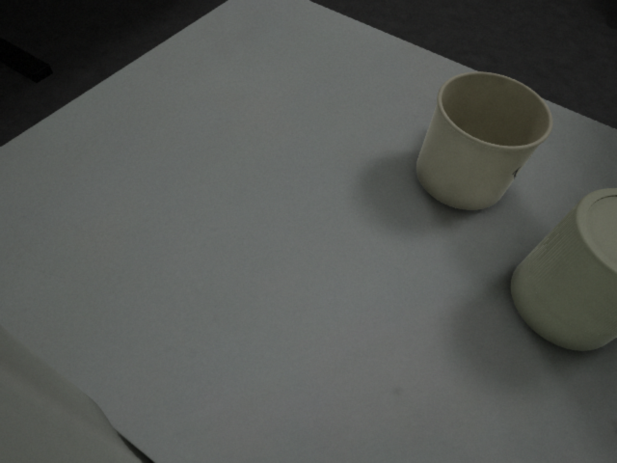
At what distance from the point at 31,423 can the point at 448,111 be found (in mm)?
407

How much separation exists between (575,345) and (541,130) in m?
0.174

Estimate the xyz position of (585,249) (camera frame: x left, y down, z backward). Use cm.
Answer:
(-17.4, 1.1, -28.5)

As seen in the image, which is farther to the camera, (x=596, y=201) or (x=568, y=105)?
(x=568, y=105)

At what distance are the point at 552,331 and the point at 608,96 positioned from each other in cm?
181.4

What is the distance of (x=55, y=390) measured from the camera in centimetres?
20.9

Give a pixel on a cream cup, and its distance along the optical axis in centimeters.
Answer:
[490,155], 35.5 centimeters

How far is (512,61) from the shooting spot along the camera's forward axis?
6.023ft

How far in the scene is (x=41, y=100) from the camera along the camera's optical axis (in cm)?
151.7

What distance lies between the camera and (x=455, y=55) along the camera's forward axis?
6.007ft

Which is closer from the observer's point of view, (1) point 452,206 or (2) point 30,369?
(2) point 30,369

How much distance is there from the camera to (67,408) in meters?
0.202

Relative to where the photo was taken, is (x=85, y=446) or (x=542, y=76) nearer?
(x=85, y=446)

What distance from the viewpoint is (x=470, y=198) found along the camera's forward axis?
1.312 feet

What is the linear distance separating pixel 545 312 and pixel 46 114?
5.269 ft

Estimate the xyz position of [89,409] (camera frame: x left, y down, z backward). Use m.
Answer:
(0.124, 0.101, -0.256)

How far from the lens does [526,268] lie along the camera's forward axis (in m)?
0.350

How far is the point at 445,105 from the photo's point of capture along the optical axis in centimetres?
41.4
